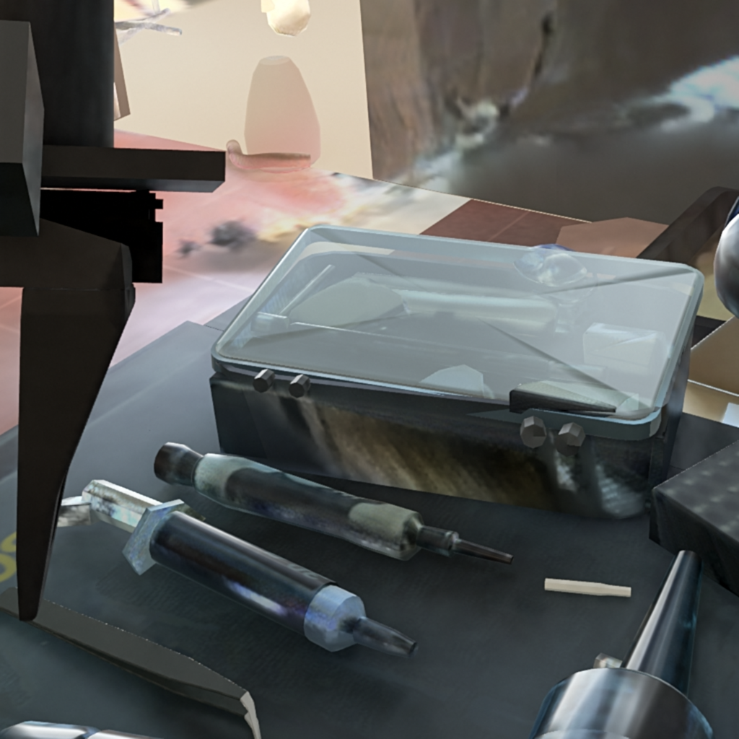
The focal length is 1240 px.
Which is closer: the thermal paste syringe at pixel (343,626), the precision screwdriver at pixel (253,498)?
thermal paste syringe
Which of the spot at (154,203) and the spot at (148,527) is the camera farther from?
spot at (148,527)
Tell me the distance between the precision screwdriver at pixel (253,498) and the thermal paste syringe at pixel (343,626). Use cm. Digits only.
7.4
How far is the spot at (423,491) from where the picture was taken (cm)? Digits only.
42.8
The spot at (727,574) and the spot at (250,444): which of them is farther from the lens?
spot at (250,444)
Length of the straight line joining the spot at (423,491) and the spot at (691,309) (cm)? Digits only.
11.1
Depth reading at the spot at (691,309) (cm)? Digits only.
42.6
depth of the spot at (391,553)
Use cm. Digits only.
39.3
